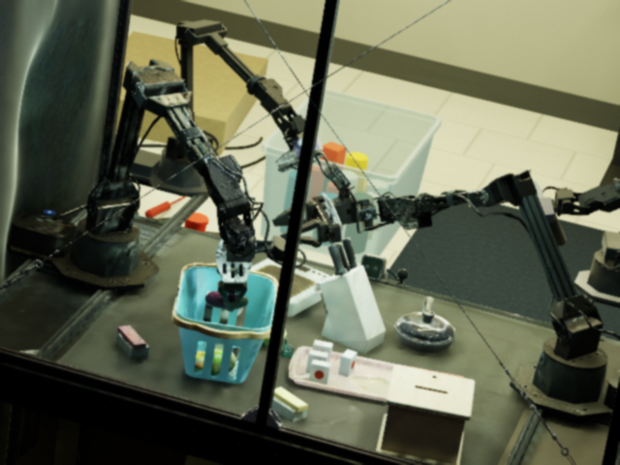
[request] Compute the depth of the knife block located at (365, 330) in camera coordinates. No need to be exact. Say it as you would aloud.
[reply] four hundred six centimetres
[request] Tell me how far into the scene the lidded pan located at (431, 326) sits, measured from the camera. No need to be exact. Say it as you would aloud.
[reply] four hundred twelve centimetres
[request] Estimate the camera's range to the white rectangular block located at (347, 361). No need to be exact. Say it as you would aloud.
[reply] three hundred ninety-five centimetres
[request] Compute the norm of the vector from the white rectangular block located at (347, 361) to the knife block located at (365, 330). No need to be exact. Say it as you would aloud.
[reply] thirteen centimetres
